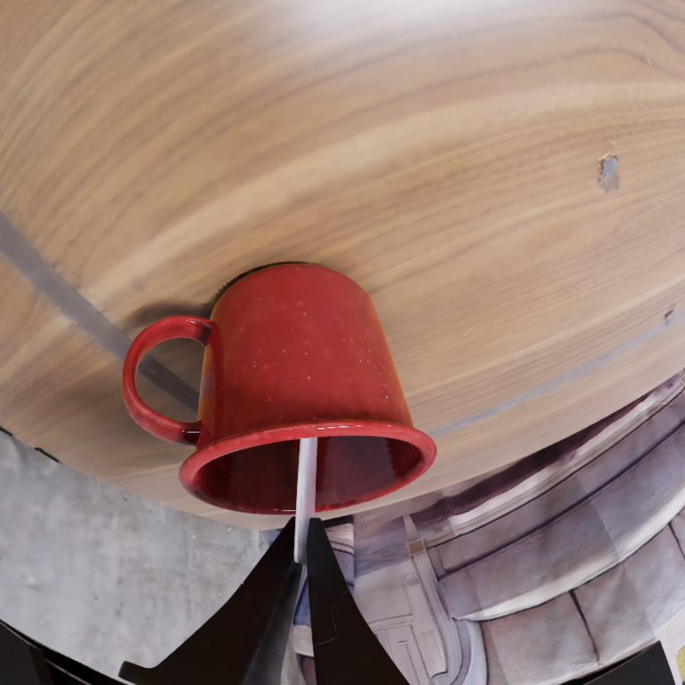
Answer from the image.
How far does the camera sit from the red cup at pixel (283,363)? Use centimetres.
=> about 9.7 centimetres
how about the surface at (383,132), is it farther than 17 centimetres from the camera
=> no
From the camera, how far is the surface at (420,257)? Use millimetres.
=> about 144 millimetres
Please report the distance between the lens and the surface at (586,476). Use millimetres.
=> about 401 millimetres
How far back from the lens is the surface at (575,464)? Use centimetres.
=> about 42.2 centimetres
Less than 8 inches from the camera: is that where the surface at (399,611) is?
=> no
